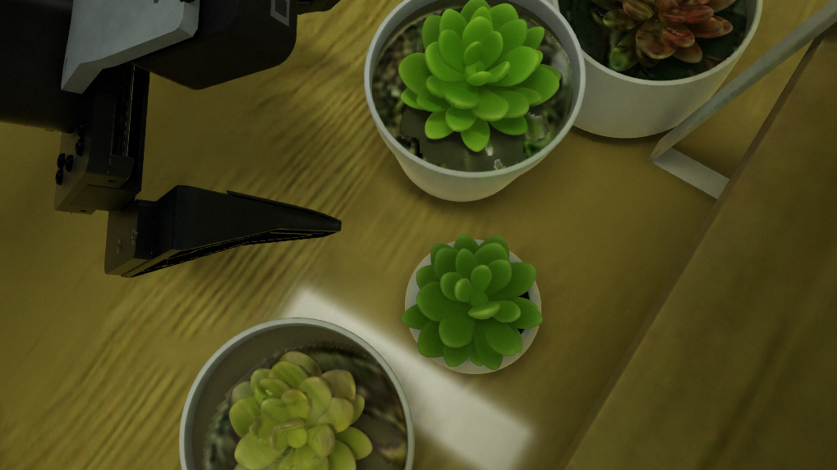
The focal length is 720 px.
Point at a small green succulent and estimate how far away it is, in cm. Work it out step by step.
Position in the image: (445, 312)
Opposite edges: (443, 365), (505, 240)
Apparent size = √((505 - 443)² + (365 - 240)²) = 140 px
Real size ≈ 6.4 cm
Depth = focal length × real size / apparent size = 720 × 6.4 / 140 = 32.9 cm
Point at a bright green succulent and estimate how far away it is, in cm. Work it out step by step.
Position in the image: (489, 118)
Opposite edges: (383, 140), (565, 19)
Apparent size = √((565 - 383)² + (140 - 19)²) = 219 px
Real size ≈ 9.4 cm
Depth = focal length × real size / apparent size = 720 × 9.4 / 219 = 30.9 cm
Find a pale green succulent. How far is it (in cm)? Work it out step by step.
Position in the image: (307, 448)
Opposite edges: (179, 442), (414, 442)
Apparent size = 414 - 179 = 235 px
Real size ≈ 9.2 cm
Depth = focal length × real size / apparent size = 720 × 9.2 / 235 = 28.2 cm
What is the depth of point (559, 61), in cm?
31.5
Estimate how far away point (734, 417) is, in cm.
20.0
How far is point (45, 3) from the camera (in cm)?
22.2
